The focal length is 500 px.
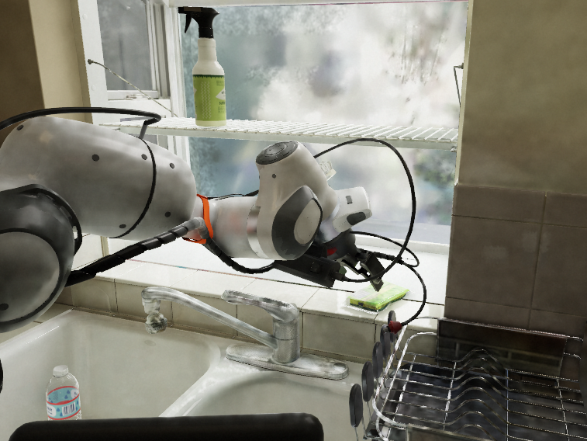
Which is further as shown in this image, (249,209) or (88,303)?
(88,303)

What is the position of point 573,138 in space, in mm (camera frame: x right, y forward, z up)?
(434, 728, 127)

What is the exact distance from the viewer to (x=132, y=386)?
1163 millimetres

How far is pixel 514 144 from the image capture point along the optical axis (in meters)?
0.765

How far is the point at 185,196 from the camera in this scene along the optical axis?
21.78 inches

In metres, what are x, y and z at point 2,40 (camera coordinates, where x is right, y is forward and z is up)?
(-0.607, 1.137, 0.378)

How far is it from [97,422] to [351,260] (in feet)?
2.062

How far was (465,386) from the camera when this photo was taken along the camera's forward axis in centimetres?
84.2

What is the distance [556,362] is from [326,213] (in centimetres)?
47.2

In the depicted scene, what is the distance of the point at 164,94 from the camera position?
1.495 m

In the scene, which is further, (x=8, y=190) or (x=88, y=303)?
(x=88, y=303)

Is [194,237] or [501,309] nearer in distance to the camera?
[194,237]

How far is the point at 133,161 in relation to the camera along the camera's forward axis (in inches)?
19.92

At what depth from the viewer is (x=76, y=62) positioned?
1201mm

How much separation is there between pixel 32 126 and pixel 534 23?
2.208ft

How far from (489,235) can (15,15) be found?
104.8cm

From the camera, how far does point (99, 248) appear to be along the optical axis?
1.307m

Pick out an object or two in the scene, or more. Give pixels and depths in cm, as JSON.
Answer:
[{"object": "green sponge", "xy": [392, 295], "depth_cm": 100.1}, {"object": "wire shelf", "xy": [437, 135], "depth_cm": 114.5}, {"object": "grey dish rack", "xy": [532, 352], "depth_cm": 81.6}]
